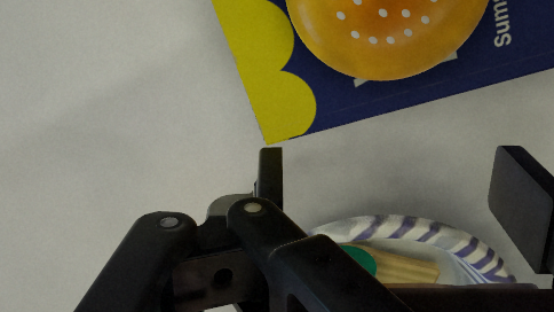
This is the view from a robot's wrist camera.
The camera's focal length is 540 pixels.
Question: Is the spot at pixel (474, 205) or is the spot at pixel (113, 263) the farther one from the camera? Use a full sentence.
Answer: Of the two, the spot at pixel (474, 205) and the spot at pixel (113, 263), the farther is the spot at pixel (474, 205).

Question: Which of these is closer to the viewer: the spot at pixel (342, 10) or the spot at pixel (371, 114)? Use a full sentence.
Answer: Of the spot at pixel (371, 114) and the spot at pixel (342, 10), the one nearer the lens is the spot at pixel (342, 10).

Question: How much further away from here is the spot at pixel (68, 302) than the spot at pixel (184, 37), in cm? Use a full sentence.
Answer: The additional distance from the camera to the spot at pixel (68, 302), beyond the spot at pixel (184, 37), is 8.6 centimetres.

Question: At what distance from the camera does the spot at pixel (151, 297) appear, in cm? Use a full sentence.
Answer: The camera's distance to the spot at pixel (151, 297) comes out to 9.6 centimetres.

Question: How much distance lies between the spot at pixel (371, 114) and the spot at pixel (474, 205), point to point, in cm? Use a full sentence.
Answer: Measured in 3D, the distance from the spot at pixel (371, 114) to the spot at pixel (474, 205) is 10.6 centimetres.

